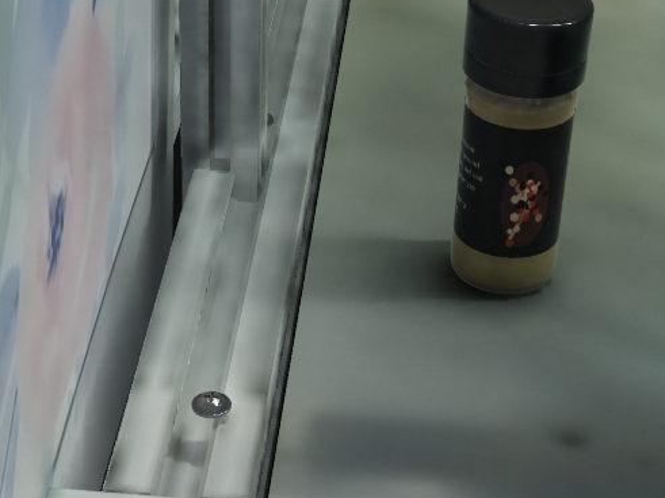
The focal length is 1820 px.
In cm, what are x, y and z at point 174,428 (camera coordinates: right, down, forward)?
(-5.1, 5.7, 58.3)

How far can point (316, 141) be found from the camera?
0.729 m

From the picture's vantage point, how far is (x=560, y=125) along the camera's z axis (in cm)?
59.9

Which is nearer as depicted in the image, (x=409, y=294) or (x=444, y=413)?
(x=444, y=413)

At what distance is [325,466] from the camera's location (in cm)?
55.2

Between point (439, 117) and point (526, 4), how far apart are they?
0.157 m

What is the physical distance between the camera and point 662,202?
0.690m

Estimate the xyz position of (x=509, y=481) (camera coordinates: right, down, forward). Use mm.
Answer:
(54, 70, 549)

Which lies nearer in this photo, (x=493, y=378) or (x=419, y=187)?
(x=493, y=378)

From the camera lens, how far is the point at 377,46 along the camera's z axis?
79.0cm

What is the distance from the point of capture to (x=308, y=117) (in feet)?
2.417

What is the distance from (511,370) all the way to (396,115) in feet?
0.570

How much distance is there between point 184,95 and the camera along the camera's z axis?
68.2cm

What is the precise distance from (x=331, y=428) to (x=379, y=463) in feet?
0.073

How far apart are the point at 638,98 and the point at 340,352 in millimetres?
226

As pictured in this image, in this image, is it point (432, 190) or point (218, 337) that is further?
point (432, 190)

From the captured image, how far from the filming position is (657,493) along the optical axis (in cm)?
54.7
